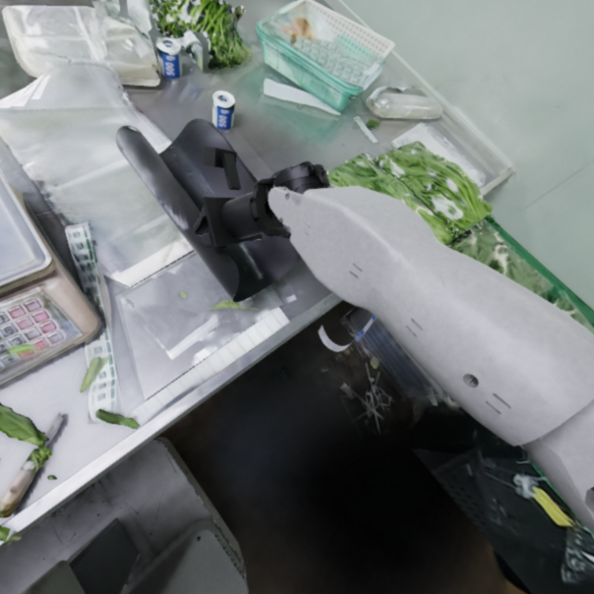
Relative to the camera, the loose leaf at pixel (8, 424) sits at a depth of 44.3 centimetres.
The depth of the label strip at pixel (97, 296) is 54.6 centimetres.
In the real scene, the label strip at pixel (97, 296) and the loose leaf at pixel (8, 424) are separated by 22.6 centimetres, point to point.
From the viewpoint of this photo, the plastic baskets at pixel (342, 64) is 84.7 centimetres away.
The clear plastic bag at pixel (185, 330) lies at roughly 56.8 centimetres from the camera.
